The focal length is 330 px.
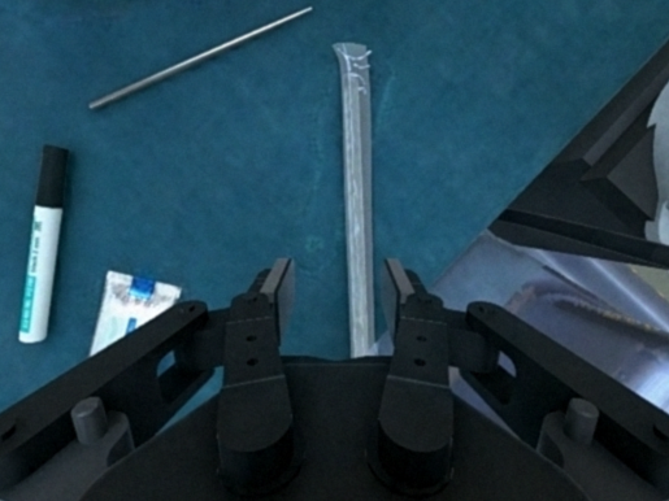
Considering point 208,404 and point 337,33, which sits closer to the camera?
point 208,404

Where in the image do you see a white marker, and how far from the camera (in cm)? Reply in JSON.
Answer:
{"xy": [37, 322], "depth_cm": 25.5}

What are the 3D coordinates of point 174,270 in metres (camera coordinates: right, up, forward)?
(-0.124, -0.015, 0.263)

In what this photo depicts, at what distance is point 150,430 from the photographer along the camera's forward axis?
0.09m

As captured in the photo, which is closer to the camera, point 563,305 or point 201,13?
point 201,13

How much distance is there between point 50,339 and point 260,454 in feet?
1.01

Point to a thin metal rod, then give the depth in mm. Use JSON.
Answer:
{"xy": [131, 87], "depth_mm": 244}

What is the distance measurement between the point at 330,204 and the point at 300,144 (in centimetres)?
5.1

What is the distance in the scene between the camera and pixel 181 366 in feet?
0.35

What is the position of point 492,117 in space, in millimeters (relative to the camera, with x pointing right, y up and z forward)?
(120, 101, 246)

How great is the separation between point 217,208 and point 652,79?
1.135 ft

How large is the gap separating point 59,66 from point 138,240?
0.14 metres

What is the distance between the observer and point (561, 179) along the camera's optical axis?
294 millimetres

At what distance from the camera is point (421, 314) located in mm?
102

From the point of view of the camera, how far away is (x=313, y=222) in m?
0.26

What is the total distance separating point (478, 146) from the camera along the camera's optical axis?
24.9 centimetres

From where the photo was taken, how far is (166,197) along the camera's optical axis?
10.12 inches

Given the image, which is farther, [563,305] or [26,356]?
[563,305]

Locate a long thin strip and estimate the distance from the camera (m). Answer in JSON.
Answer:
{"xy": [360, 78], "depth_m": 0.233}

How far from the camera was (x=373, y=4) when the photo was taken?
9.42 inches
